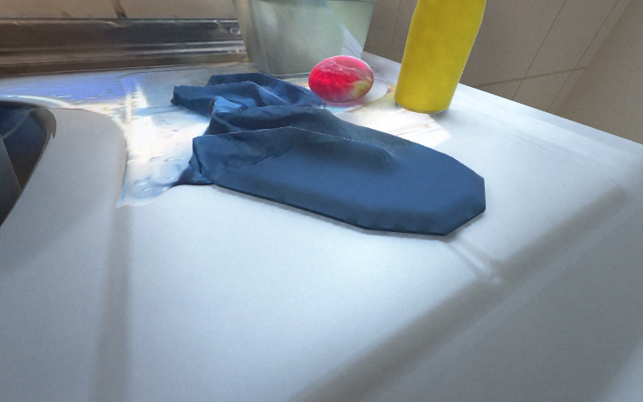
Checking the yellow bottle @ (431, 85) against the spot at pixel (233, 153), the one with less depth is the spot at pixel (233, 153).
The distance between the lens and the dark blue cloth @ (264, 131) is 149 millimetres.
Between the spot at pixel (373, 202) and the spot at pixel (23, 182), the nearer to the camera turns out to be the spot at pixel (373, 202).
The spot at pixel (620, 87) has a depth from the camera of 966 millimetres.
